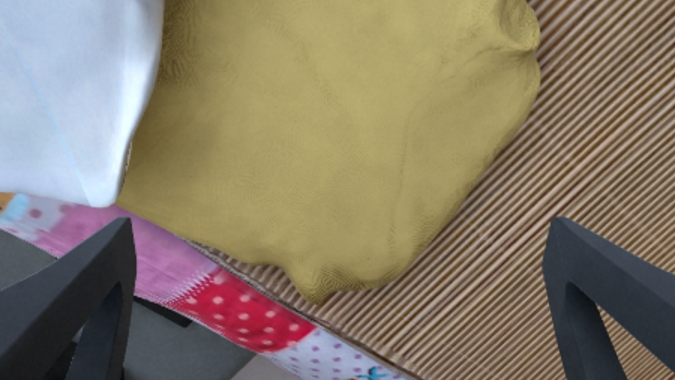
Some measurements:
| the surface at (206, 293)-the surface at (444, 27) closer to camera | the surface at (444, 27) |
| the surface at (327, 11) z distance from camera | 420mm |
| the surface at (366, 153) to the surface at (206, 293) dist | 157mm |
| more distant: the surface at (300, 137) or the surface at (27, 286) | the surface at (300, 137) |
| camera depth of the surface at (299, 268) | 508mm |
